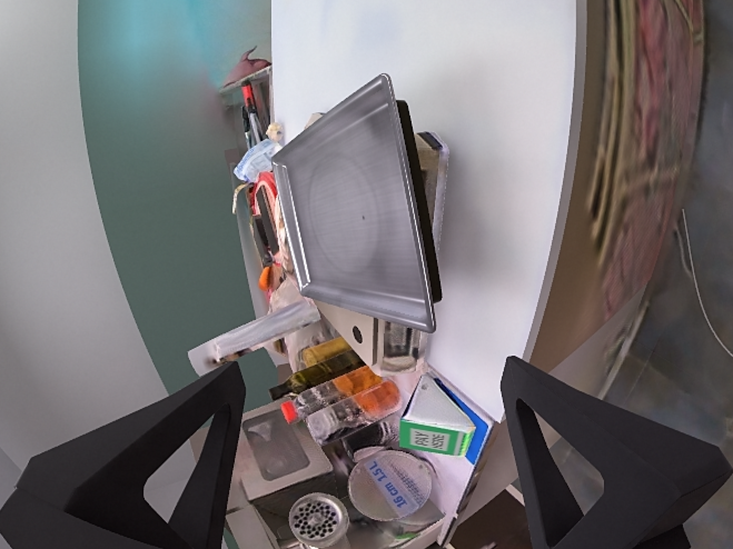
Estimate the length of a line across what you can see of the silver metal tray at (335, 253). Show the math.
Actual size ≈ 24.2 cm
Edge pixels: (334, 106), (376, 317)
Size in the image = √((376 − 334)² + (317 − 106)²) = 215 px
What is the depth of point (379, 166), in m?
0.344
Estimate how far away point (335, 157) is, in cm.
41.0
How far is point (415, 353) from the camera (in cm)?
52.3
